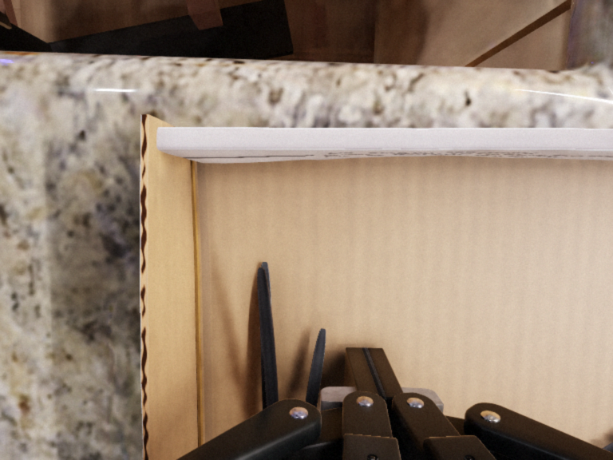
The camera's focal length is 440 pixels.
<question>Estimate the true distance between the spot at 488,290 and the black zip tie @ 266,323. [millimeters]</question>
<answer>84</answer>
<question>Estimate the true distance between the spot at 207,216 and the spot at 95,44. [millimeters]</question>
<answer>904</answer>
<question>Estimate the true distance between the spot at 124,416 and the spot at 223,334. [millimeters]</question>
<answer>52</answer>
<question>Estimate the true distance between the spot at 502,29 and the spot at 232,69. [millimeters]</question>
<answer>248</answer>
<question>What's the camera's distance to the black zip tie @ 266,323, in millimeters?</question>
<answer>149</answer>
<question>Find the distance between the spot at 488,290 and the camera. [millimeters]</question>
<answer>166</answer>
<question>Along the viewing direction, how far away is the spot at 502,29, in millimeters?</question>
<answer>321</answer>
